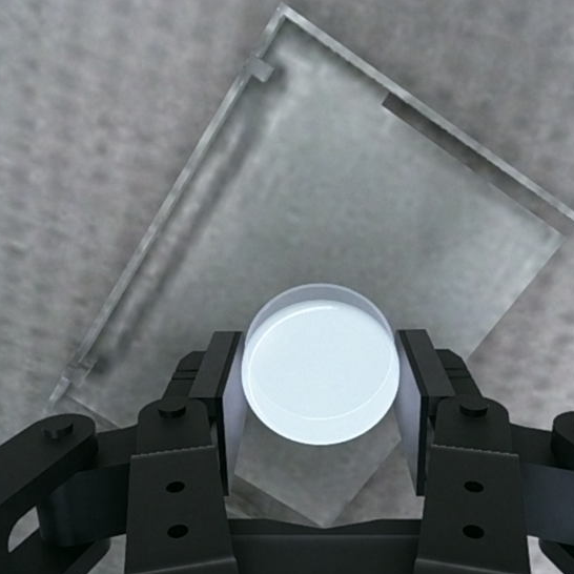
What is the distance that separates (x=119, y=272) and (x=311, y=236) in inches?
2.39

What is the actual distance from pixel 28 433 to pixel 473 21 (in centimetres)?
14.8

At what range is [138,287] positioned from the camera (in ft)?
0.657

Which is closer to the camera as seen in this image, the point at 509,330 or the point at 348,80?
the point at 348,80

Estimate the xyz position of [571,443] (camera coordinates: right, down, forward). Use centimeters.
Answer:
(4.5, 2.5, 10.2)

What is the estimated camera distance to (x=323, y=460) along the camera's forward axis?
217 millimetres

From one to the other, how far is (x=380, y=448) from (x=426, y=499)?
0.136m

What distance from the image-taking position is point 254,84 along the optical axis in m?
0.180

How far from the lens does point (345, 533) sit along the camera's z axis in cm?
8.6

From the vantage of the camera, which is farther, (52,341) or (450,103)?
(52,341)

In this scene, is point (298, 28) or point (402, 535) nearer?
point (402, 535)

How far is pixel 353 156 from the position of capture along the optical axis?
185 millimetres

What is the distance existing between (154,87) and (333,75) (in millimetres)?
50

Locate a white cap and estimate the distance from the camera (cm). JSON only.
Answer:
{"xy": [310, 343], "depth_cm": 14.7}

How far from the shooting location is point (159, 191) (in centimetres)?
19.3

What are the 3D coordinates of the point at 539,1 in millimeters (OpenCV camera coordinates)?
(67, -75, 173)

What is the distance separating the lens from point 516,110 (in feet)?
0.595

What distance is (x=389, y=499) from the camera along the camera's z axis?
0.223 meters
